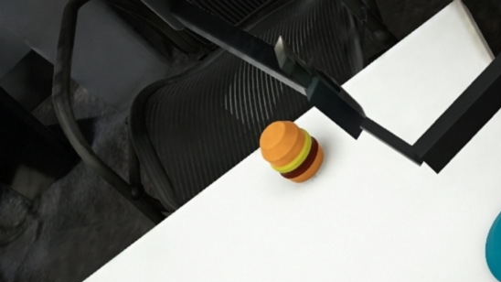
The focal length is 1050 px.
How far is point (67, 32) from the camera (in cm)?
200.6
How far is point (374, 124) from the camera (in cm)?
70.8
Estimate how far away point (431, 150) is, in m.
0.695
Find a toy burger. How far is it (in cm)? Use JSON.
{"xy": [287, 147], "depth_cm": 108.6}
